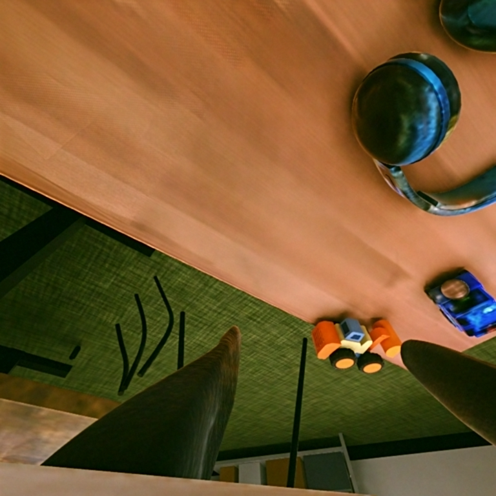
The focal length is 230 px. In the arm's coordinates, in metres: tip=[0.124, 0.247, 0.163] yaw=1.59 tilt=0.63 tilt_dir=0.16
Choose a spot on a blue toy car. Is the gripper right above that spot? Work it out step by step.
Blue toy car: pixel (472, 313)
Spot straight below the gripper: (284, 227)
Offset right in the picture: about 0.201 m
Offset up in the picture: about -0.084 m
Picture right, in the arm's axes = (cos(yaw), sin(yaw)) = (cos(1.59), sin(1.59)) = (-0.019, 1.000)
Picture up, in the arm's axes = (-sin(yaw), cos(yaw)) = (-1.000, -0.019)
Move = offset right * picture right + offset up * picture up = 0.201 * (-0.019, 1.000) + (-0.084) * (-1.000, -0.019) = (0.080, 0.203) m
Target = tip + move = (0.124, 0.247) + (0.080, 0.203) = (0.204, 0.450) m
Distance to move = sqrt(0.080^2 + 0.203^2) = 0.218 m
Lined up (within 0.02 m)? 0.218 >= 0.02, so no
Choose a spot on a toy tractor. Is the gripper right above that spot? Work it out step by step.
Toy tractor: pixel (354, 347)
Spot straight below the gripper: (284, 227)
Offset right in the picture: about 0.097 m
Offset up in the picture: about -0.163 m
Picture right, in the arm's axes = (cos(yaw), sin(yaw)) = (cos(1.59), sin(1.59)) = (-0.019, 1.000)
Picture up, in the arm's axes = (-sin(yaw), cos(yaw)) = (-1.000, -0.019)
Move = offset right * picture right + offset up * picture up = 0.097 * (-0.019, 1.000) + (-0.163) * (-1.000, -0.019) = (0.161, 0.100) m
Target = tip + move = (0.124, 0.247) + (0.161, 0.100) = (0.285, 0.347) m
Distance to move = sqrt(0.161^2 + 0.100^2) = 0.190 m
Lined up (within 0.02 m)? 0.190 >= 0.02, so no
